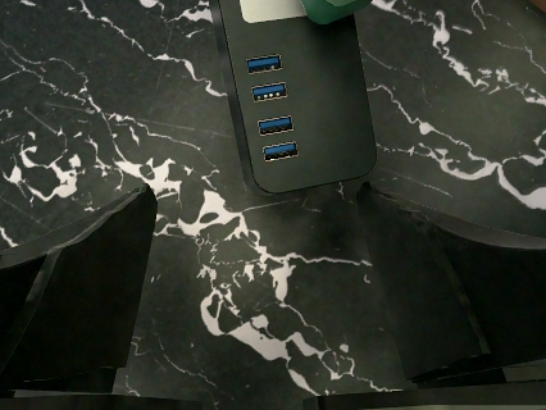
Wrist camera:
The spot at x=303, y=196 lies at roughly eighteen centimetres from the camera.
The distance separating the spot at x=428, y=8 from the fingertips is fifteen centimetres.
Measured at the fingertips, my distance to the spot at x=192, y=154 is six centimetres.
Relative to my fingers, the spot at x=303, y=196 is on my right.
